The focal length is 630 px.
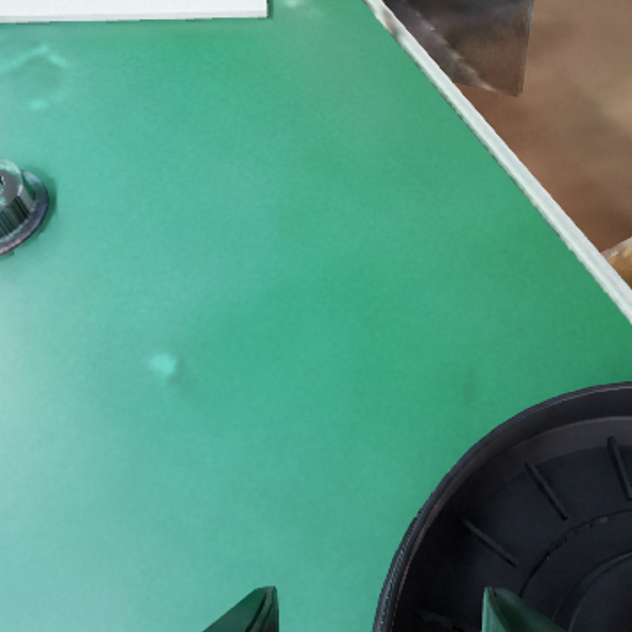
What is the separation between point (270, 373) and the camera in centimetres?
24.0

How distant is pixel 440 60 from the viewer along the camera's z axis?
0.683 meters

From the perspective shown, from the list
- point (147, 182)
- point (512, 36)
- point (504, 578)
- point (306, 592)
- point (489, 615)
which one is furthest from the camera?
point (512, 36)

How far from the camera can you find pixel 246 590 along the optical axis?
0.641 ft

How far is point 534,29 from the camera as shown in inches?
64.92

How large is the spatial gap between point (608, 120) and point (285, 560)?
1495 mm

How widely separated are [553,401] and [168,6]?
0.348 meters

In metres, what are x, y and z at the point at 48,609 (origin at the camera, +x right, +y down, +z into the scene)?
(-0.080, 0.089, 0.197)

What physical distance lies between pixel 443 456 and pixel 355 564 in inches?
1.85

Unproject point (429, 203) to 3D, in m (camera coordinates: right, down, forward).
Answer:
(0.053, -0.051, 0.286)

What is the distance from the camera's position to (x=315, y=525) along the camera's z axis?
0.205 m

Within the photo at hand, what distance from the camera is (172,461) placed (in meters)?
0.222

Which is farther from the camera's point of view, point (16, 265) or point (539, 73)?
point (539, 73)

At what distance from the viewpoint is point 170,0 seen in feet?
1.285

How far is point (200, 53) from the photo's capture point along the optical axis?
0.365m

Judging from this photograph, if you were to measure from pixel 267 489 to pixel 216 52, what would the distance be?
0.855ft

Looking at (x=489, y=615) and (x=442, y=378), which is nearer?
(x=489, y=615)

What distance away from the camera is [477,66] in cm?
66.9

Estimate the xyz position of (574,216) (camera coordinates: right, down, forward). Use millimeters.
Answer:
(529, -203, 1254)

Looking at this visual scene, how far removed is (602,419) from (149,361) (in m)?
0.163

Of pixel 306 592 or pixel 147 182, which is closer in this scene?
pixel 306 592

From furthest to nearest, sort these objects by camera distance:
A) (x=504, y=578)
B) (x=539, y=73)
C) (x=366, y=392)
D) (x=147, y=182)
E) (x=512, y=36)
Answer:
(x=539, y=73), (x=512, y=36), (x=147, y=182), (x=366, y=392), (x=504, y=578)

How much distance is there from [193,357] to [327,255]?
2.82 inches
